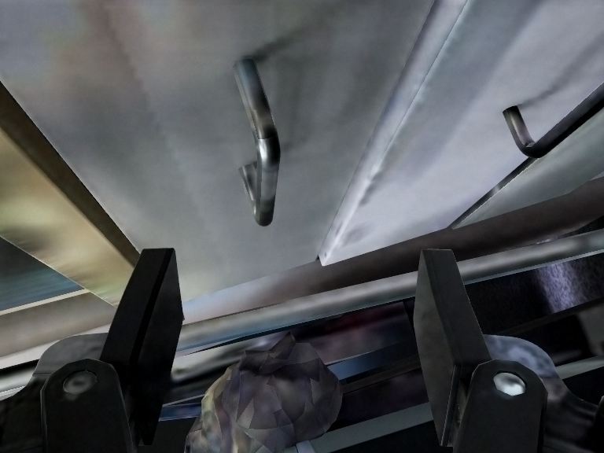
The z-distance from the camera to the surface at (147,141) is 25.0 cm.
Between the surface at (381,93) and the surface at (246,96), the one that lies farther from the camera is the surface at (381,93).
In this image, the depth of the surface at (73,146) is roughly 23.4 cm.
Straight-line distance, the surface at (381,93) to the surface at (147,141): 10.5 cm.
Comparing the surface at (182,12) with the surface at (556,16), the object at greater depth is the surface at (556,16).
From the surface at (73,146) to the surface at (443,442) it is 17.5 cm.
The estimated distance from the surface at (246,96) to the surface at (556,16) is 12.4 cm.
